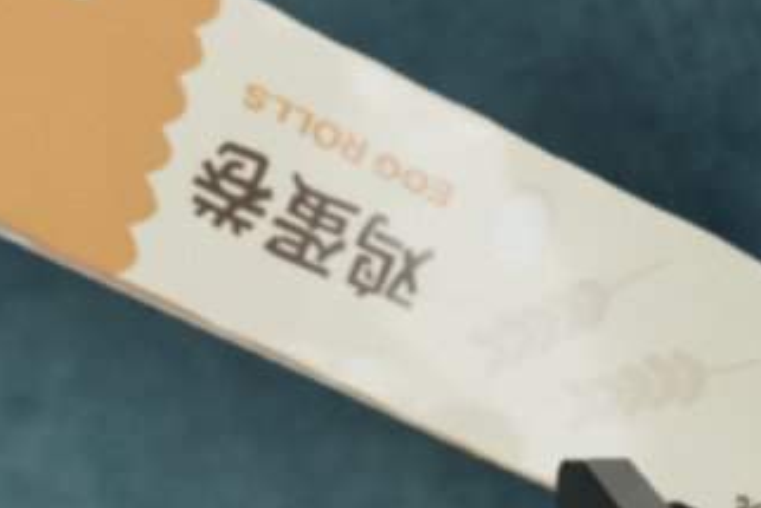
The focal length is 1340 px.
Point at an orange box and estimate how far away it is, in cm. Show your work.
Position in the image: (185, 168)
Edge pixels: (310, 377), (448, 100)
Apparent span = sqrt((448 - 310)^2 + (377 - 100)^2) = 309 px
True span ≈ 5.3 cm
Distance = focal length * true span / apparent span = 1340 * 5.3 / 309 = 23.0 cm
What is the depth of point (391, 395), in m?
0.226
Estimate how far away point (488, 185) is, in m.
0.231
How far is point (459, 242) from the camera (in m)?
0.229
